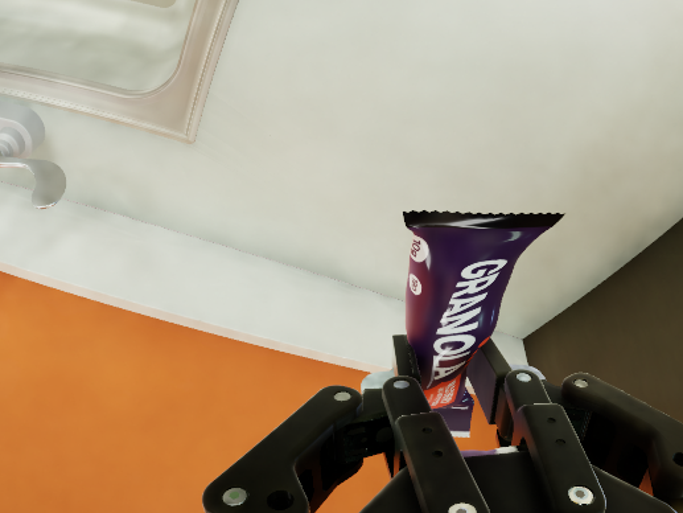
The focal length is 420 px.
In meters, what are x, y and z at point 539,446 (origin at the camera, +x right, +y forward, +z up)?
(0.045, 0.080, -0.042)

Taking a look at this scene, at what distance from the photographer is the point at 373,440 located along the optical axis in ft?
0.377

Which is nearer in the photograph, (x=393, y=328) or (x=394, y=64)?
(x=394, y=64)

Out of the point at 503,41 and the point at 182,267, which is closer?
the point at 503,41

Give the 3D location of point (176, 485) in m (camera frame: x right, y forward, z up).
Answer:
(-0.143, 0.299, -0.192)

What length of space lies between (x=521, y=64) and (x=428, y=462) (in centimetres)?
32.0

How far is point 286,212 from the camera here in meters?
0.424

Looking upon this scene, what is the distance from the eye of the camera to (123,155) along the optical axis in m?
0.366

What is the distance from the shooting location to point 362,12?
10.76 inches

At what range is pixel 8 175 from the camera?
0.369 m

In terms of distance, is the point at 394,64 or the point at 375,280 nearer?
the point at 394,64

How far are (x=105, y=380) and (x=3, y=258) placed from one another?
0.561 feet

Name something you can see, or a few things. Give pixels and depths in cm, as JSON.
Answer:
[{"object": "purple snack bar", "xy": [460, 311], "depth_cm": 13.0}]

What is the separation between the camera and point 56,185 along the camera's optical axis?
11.18 inches

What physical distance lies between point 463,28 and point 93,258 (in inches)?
15.67

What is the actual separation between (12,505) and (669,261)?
28.24 inches

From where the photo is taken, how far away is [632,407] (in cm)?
9.4

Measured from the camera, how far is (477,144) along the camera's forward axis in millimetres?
356
